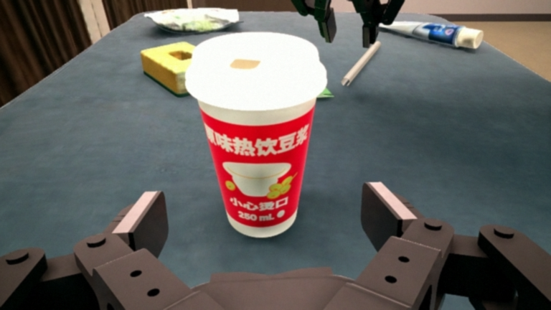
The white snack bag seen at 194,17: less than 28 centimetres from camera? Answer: No.
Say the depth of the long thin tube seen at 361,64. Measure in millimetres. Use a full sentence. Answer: Measured from the camera, the long thin tube seen at 361,64 is 484 millimetres away.
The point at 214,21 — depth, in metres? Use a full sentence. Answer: Along the camera's viewing axis, the point at 214,21 is 0.642 metres out.
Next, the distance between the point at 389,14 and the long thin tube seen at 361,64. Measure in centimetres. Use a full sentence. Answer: The real-world distance between the point at 389,14 and the long thin tube seen at 361,64 is approximately 15.2 centimetres.
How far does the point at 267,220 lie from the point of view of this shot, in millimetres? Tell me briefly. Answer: The depth of the point at 267,220 is 222 millimetres.
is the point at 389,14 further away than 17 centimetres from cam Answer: Yes.
